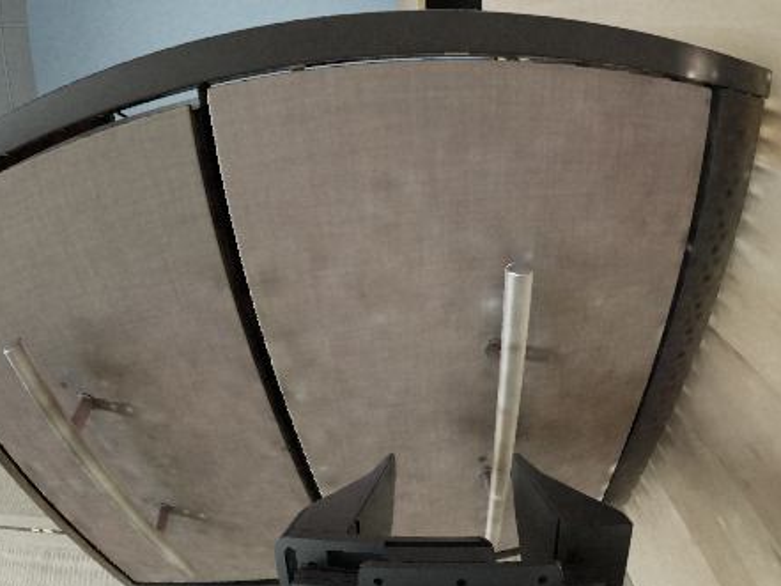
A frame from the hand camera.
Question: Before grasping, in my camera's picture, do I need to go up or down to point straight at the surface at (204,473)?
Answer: Down.

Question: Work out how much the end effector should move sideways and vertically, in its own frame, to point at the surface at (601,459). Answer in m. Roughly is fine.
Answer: Right: 0.10 m; down: 0.03 m.

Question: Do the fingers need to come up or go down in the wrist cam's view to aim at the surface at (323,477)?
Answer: Down.

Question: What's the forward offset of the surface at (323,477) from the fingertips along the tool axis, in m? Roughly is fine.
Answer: About 0.04 m.

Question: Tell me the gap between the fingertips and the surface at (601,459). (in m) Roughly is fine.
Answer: About 0.14 m.

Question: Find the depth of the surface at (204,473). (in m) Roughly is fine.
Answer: About 0.22 m.

